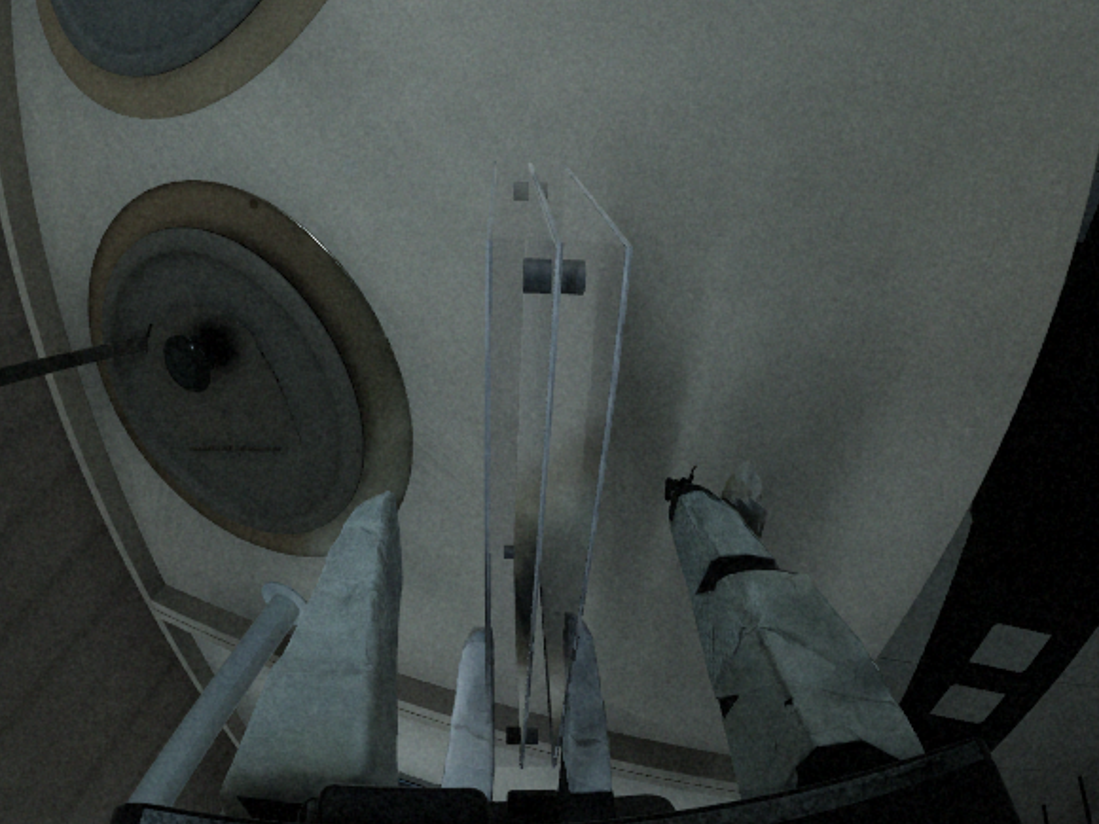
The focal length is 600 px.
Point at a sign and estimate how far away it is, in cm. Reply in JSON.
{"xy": [548, 372], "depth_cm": 9.9}
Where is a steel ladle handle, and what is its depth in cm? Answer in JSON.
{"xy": [19, 372], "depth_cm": 31.4}
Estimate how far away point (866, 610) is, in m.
0.34
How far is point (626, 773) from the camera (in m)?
0.49
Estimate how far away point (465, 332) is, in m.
0.31
